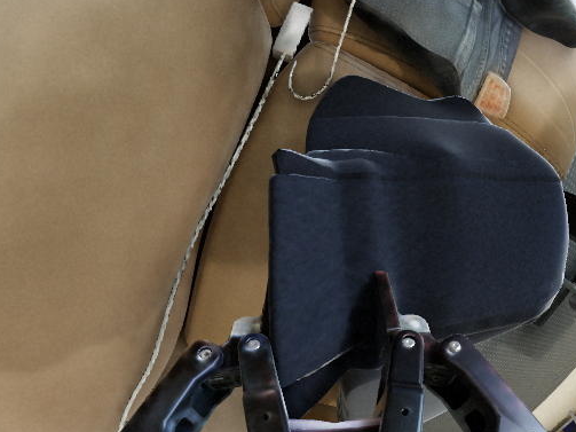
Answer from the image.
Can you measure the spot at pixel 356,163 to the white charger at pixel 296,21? 260 mm
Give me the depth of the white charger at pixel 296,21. 293 mm
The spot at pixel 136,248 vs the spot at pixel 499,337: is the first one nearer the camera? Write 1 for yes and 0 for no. 1
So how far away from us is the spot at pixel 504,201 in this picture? 131 mm
